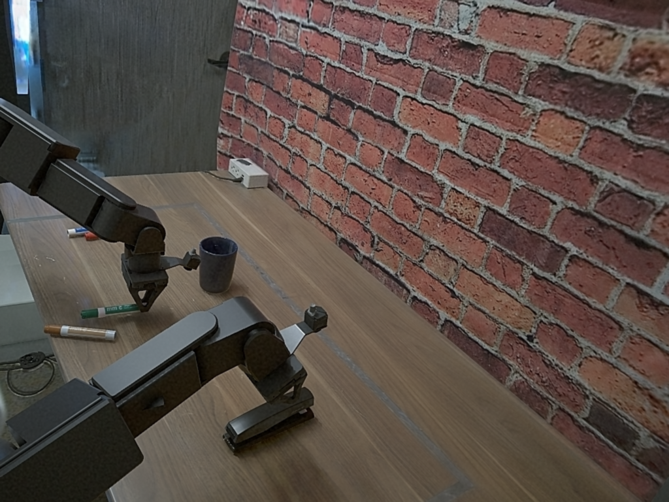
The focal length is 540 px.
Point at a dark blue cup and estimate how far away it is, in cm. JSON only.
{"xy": [220, 253], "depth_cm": 119.8}
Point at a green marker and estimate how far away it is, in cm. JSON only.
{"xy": [104, 312], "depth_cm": 101.1}
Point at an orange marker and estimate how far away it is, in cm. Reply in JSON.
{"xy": [98, 334], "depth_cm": 97.1}
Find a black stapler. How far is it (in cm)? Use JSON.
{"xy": [273, 418], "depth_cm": 84.7}
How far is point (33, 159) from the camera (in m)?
0.89
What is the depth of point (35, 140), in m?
0.89
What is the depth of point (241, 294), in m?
1.19
